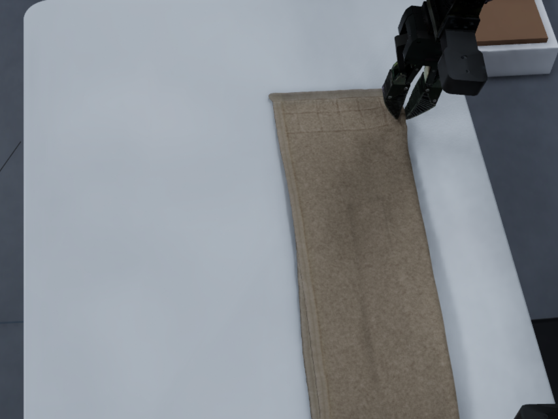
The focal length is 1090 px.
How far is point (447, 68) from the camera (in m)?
1.234
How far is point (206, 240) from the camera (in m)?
1.351
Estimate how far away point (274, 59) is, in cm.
153.9
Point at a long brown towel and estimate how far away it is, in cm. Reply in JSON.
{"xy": [363, 151], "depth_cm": 145.0}
